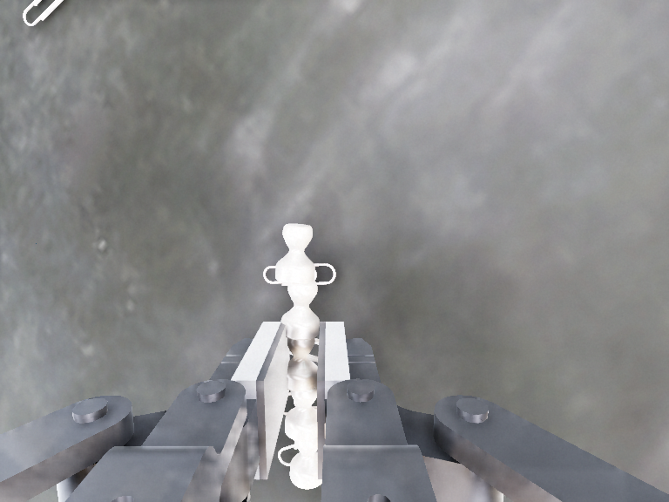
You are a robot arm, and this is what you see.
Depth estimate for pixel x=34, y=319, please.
From the viewpoint of this photo, pixel x=34, y=319 is 17.2 cm away.
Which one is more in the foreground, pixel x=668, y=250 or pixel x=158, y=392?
Between pixel x=668, y=250 and pixel x=158, y=392, the lens is nearest to pixel x=668, y=250.
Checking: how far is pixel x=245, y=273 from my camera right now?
From where the picture was taken, pixel x=245, y=273 is about 14.6 cm away.
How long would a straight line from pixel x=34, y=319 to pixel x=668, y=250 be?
The segment joining pixel x=34, y=319 and pixel x=668, y=250 has a length of 23.4 cm.
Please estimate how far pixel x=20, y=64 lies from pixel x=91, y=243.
Measured in 3D, the distance from pixel x=20, y=64 to pixel x=91, y=243 is 7.3 cm.
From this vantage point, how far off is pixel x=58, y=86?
Pixel x=58, y=86 lies at roughly 15.2 cm from the camera.
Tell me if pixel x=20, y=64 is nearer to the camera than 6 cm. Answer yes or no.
No.
